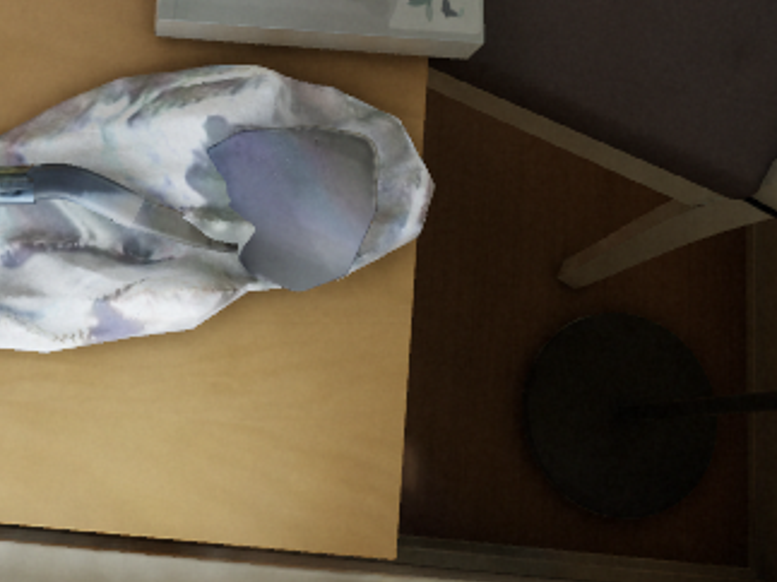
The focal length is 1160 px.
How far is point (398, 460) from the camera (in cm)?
64.3
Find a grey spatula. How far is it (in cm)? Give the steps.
Position in the image: (306, 244)
Endpoints: (285, 127), (329, 280)
Apparent size = sqrt((329 - 285)^2 + (280 - 127)^2) = 159 px
Actual size ≈ 8.5 cm
Depth = focal length * actual size / apparent size = 1160 * 8.5 / 159 = 62.0 cm
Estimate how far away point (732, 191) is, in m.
1.000
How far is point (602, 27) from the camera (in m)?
0.992
